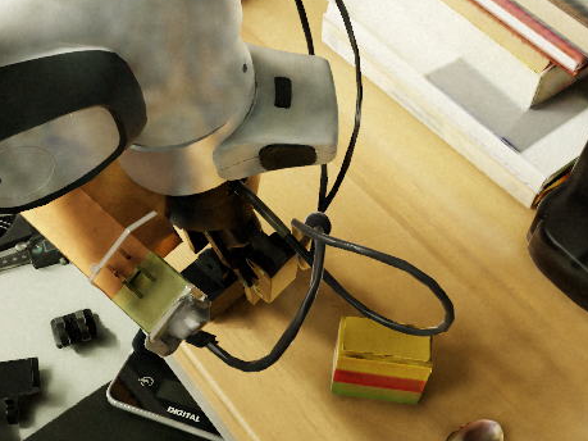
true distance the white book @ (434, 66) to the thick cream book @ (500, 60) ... 5.8 cm
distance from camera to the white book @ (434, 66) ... 70.3 cm
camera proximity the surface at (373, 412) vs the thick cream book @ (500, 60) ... the surface at (373, 412)
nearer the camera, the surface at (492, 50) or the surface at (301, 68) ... the surface at (301, 68)
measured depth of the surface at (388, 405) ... 56.5 cm
